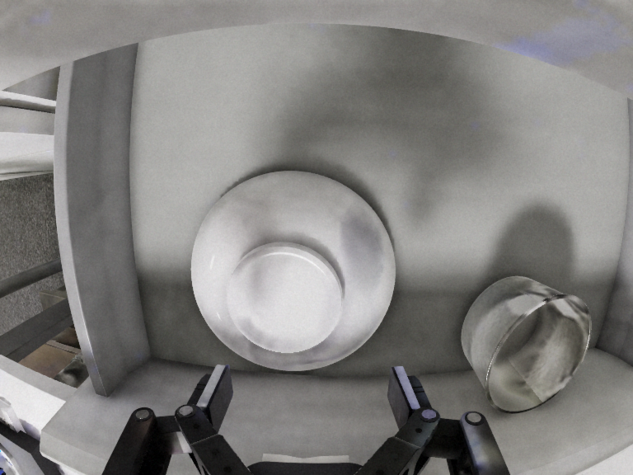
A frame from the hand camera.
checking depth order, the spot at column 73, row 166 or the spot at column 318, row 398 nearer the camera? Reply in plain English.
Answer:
Of the spot at column 73, row 166 and the spot at column 318, row 398, the shallower in depth is the spot at column 73, row 166.
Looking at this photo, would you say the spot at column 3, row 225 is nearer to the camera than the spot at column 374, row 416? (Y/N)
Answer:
N
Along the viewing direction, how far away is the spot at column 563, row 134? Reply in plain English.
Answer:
In this image, the depth of the spot at column 563, row 134 is roughly 20.8 centimeters.
